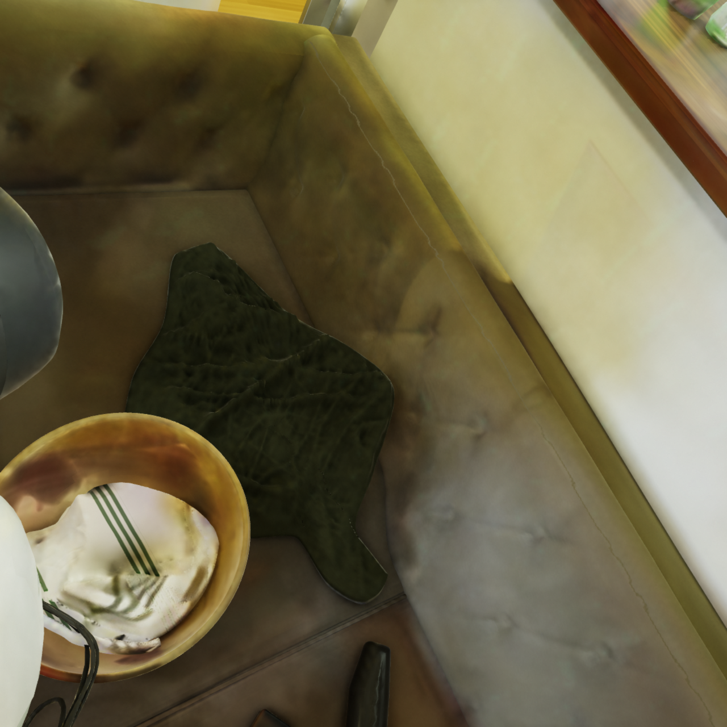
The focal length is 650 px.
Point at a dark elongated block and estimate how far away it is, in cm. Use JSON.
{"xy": [365, 685], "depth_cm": 82.8}
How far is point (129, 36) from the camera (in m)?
0.94
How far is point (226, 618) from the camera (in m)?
0.84
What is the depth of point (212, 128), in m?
1.14
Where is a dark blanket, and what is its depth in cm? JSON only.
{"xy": [292, 394], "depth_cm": 99.1}
